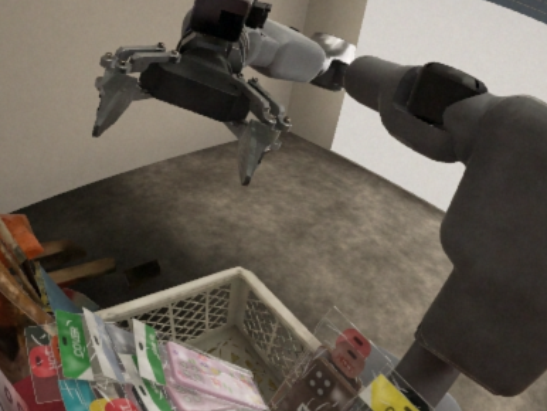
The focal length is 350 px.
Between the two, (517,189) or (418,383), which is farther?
(418,383)

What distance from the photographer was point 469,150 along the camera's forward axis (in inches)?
14.63

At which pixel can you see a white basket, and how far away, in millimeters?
(237, 305), 587 millimeters

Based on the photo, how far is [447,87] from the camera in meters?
0.37

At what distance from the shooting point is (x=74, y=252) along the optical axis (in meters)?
1.36

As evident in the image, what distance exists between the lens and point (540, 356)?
1.116 ft

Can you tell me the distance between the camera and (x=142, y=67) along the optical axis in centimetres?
22.1

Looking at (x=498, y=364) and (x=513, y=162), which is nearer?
(x=513, y=162)

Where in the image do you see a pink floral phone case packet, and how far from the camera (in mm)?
(216, 381), 416 mm

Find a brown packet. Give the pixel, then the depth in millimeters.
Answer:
[303, 408], 403 millimeters

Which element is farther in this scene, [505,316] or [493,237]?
[505,316]

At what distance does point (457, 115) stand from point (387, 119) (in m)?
0.10

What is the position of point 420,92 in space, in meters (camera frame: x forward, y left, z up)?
(0.401, -0.181, 0.142)

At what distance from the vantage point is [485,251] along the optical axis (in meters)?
0.35

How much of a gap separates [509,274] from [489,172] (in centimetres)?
12.0

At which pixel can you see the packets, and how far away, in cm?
(70, 342), 33.1 cm

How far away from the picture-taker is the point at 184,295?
0.50m

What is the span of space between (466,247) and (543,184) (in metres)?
0.12

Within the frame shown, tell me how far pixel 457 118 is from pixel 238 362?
19.09 inches

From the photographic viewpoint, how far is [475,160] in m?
0.35

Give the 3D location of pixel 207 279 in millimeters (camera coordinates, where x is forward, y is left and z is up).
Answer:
(520, 100, -112)
